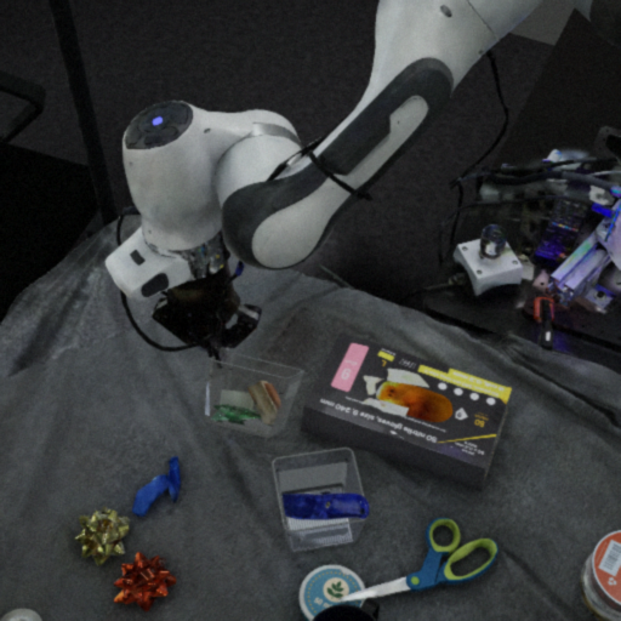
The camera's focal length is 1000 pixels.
3D distance between the red bow at (137, 585) and the stop switch box at (495, 275) (feet) = 2
3D distance between pixel (528, 138) and the clear tray at (245, 396) (feet) = 3
3D distance between the gold bow at (100, 542) and pixel (403, 187) (feet) = 5
3D distance between pixel (547, 175) and pixel (231, 433) (feet) = 2
3D distance between pixel (399, 500) and pixel (200, 314) (feet) = 1
the gold bow at (100, 542) depth value (feet) = 4
depth of the red bow at (137, 585) (feet) = 4
